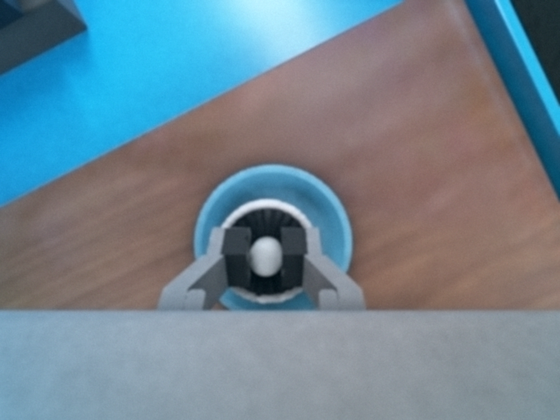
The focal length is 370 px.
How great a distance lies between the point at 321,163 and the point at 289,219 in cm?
4.2

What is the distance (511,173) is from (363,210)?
7.7 cm

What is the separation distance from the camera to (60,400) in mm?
82

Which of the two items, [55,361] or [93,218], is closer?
[55,361]

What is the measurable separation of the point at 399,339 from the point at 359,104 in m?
0.126

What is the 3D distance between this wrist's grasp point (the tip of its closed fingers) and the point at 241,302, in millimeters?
43

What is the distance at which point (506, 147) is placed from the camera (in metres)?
0.187

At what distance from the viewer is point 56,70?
22.5 cm

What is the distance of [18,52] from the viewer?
0.695ft

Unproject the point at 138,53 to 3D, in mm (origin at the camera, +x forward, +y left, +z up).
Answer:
(224, 86, 95)

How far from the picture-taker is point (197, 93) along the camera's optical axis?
225mm

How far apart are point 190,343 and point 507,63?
193mm

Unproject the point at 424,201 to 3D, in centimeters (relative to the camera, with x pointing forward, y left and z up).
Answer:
(18.8, -7.4, 0.4)

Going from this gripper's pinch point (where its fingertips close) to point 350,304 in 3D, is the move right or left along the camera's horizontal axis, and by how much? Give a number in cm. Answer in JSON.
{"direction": "right", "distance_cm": 2.7}

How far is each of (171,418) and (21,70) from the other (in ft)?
0.776

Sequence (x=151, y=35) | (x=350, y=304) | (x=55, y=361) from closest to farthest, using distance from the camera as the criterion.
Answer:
(x=55, y=361) → (x=350, y=304) → (x=151, y=35)

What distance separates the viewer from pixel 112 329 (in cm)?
9.6

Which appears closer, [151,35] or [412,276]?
[412,276]

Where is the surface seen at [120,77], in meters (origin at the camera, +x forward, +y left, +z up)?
(0.225, 0.097, 0.081)

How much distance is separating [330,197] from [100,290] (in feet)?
0.415

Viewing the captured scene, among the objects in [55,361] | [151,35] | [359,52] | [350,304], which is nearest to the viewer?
[55,361]

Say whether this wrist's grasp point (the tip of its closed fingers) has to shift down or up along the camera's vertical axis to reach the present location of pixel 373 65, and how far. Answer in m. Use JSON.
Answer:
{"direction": "up", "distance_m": 0.084}

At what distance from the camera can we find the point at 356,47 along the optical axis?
18.5cm

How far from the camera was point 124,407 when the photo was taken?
81 millimetres

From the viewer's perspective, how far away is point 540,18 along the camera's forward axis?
2.140 feet

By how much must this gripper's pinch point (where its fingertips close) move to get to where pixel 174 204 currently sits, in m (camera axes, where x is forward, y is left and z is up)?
(0.036, 0.048, 0.014)
